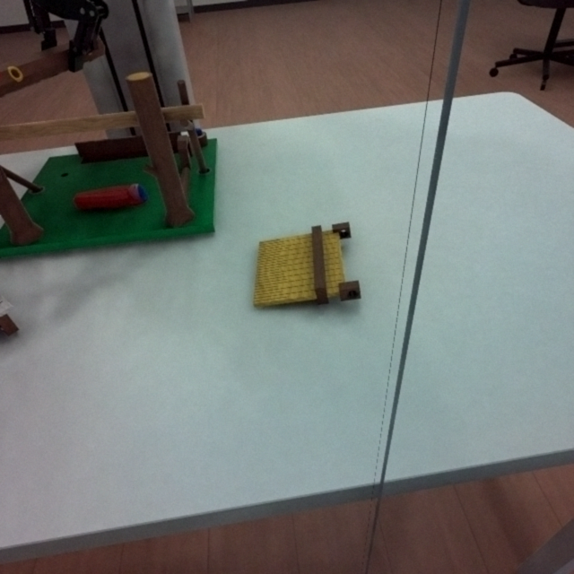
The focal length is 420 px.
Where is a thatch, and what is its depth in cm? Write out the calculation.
Pixel: (323, 277)
Opposite edges: (255, 274), (342, 261)
Apparent size = sqrt((342 - 255)^2 + (274 - 261)^2) = 88 px
Real size: about 8.5 cm
Distance = focal length * real size / apparent size = 420 * 8.5 / 88 = 40.6 cm
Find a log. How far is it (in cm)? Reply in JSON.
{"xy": [27, 72], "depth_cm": 41.8}
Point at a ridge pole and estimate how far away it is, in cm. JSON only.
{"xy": [117, 123], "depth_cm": 41.4}
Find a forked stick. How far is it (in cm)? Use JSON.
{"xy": [194, 136], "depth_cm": 46.1}
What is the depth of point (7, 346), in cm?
37.4
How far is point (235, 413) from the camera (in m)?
0.310
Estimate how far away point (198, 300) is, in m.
0.400
